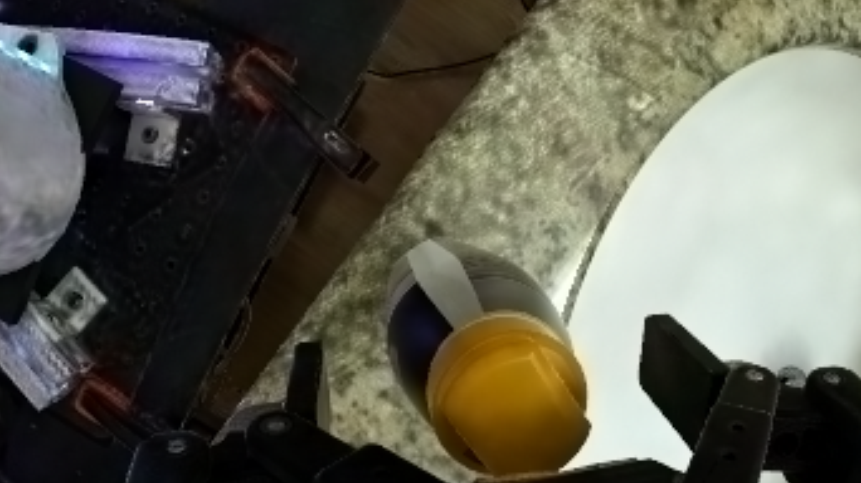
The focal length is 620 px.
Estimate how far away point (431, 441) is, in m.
0.313
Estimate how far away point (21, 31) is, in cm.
34.0
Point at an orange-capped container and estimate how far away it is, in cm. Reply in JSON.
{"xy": [446, 280], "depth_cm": 16.4}
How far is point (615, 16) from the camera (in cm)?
29.5
